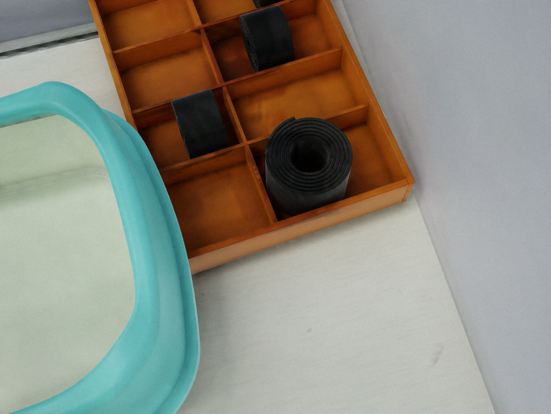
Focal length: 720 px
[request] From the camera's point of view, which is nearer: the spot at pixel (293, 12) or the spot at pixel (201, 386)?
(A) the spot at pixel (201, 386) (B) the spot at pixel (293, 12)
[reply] (A) the spot at pixel (201, 386)
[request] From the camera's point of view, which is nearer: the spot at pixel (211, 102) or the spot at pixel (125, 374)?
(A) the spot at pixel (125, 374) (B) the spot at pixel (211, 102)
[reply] (A) the spot at pixel (125, 374)
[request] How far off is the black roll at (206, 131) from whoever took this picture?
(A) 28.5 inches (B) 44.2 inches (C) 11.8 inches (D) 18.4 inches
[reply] (A) 28.5 inches
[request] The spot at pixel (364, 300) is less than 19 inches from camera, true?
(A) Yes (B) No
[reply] (B) No
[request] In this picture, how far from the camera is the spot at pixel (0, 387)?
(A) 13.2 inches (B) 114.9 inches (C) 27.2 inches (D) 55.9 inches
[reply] (C) 27.2 inches
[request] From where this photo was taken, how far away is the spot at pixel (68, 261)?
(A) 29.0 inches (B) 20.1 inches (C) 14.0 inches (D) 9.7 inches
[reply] (A) 29.0 inches
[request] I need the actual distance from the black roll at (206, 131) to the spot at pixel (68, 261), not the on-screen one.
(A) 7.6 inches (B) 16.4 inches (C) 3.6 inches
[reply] (A) 7.6 inches
